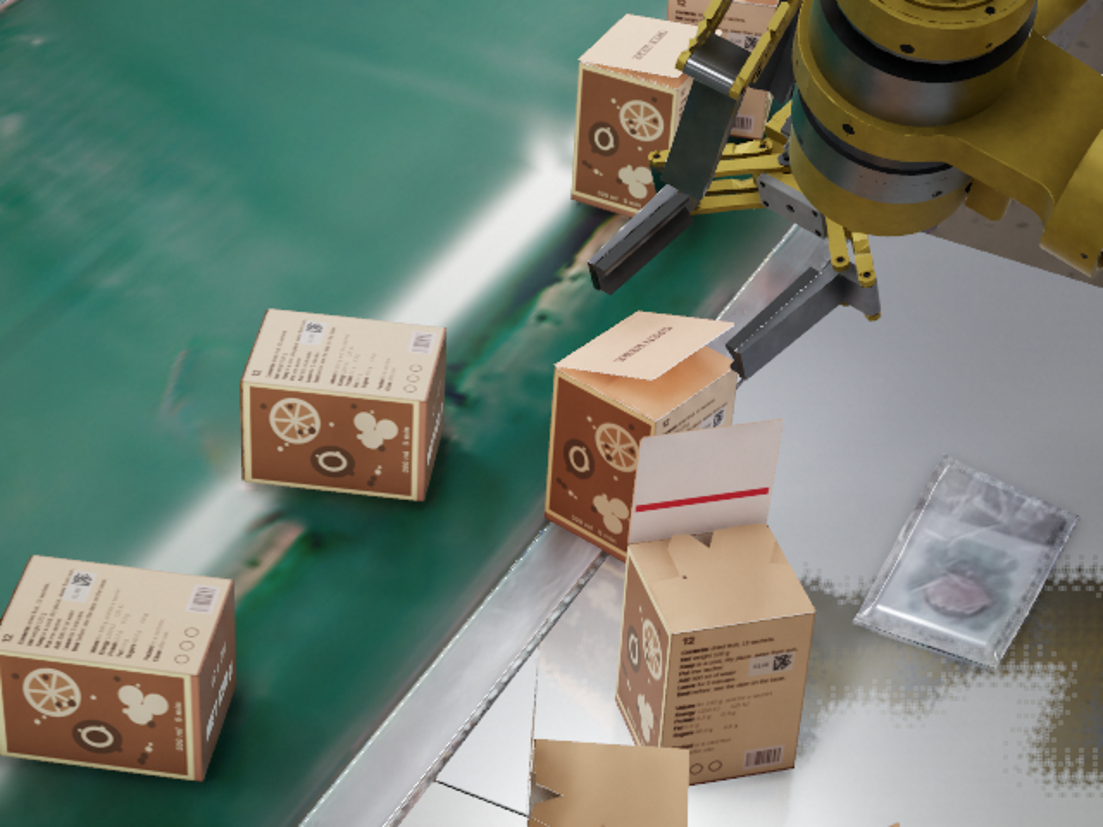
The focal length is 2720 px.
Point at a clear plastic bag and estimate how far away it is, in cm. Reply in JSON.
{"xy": [938, 583], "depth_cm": 147.8}
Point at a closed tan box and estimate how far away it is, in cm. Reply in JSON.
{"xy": [305, 381], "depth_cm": 149.0}
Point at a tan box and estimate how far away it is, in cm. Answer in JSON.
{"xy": [683, 643], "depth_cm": 128.9}
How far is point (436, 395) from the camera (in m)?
1.526
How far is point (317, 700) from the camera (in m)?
1.387
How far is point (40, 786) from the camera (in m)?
1.328
